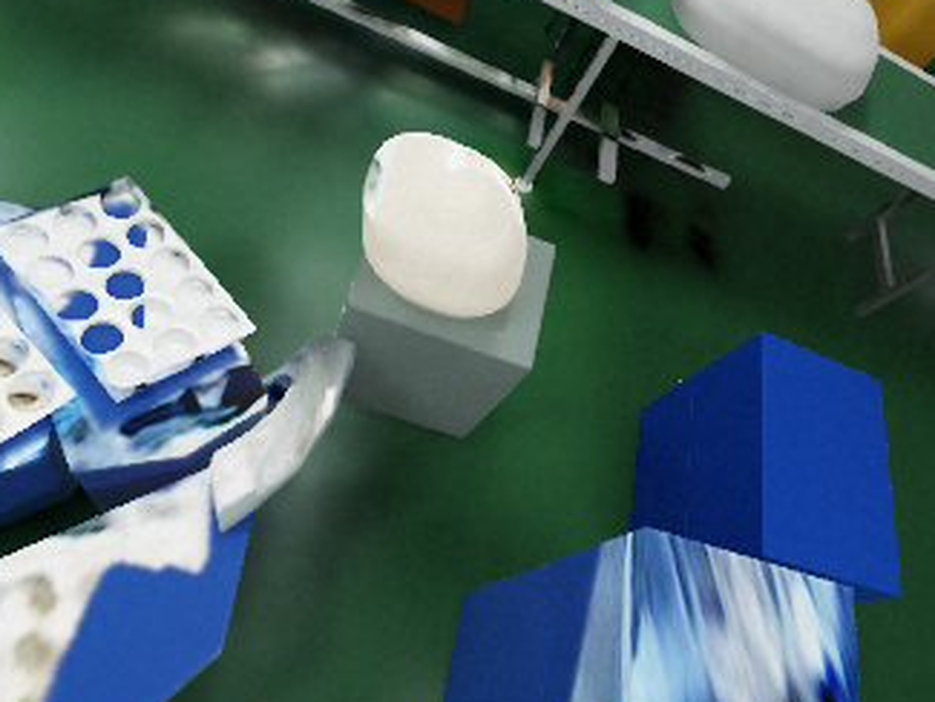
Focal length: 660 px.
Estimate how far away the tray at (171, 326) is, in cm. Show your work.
Actual span ≈ 44.9 cm
Opposite edges: (57, 201), (186, 365)
Span in the image = sqrt((186 - 57)^2 + (365 - 201)^2) = 209 px
Distance = focal length * actual span / span in the image = 660 * 44.9 / 209 = 141.8 cm
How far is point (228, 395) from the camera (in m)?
1.384
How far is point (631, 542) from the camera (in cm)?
104.4
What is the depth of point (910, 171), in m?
2.155
